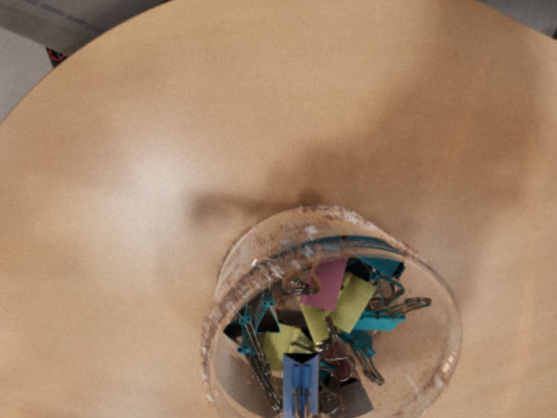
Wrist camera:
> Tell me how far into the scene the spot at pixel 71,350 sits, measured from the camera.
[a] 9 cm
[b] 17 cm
[b] 17 cm
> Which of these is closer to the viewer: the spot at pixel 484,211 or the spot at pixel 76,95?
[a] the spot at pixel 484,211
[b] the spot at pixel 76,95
[b] the spot at pixel 76,95
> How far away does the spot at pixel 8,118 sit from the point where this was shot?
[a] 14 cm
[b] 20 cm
[a] 14 cm
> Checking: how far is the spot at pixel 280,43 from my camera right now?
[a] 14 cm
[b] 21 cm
[a] 14 cm
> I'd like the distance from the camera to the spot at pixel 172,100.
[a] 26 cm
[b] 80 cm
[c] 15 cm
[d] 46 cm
[c] 15 cm
